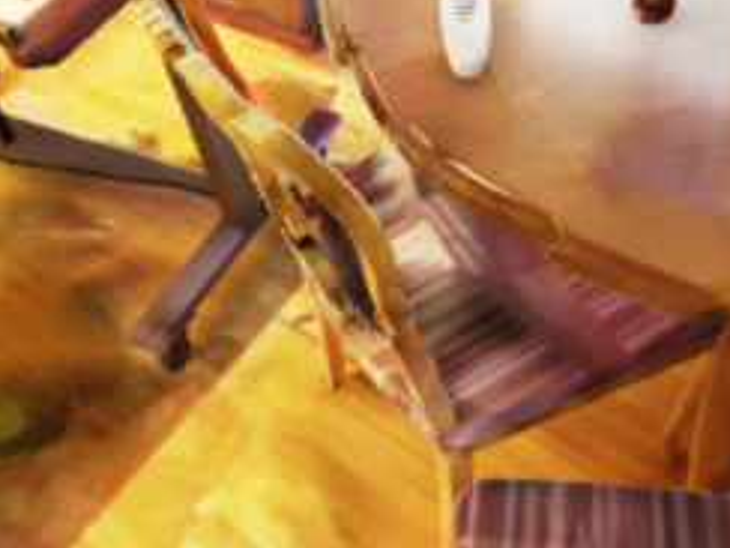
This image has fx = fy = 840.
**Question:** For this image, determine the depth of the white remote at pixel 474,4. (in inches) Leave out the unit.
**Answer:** 32.7

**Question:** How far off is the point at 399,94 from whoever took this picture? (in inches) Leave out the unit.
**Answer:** 31.4

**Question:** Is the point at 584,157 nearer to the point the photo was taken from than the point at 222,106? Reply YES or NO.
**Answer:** NO

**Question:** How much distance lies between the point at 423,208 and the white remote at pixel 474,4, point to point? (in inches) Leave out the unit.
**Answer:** 12.6

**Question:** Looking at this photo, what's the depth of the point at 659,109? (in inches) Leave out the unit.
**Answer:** 29.0

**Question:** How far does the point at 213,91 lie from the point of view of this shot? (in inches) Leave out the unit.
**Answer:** 22.8

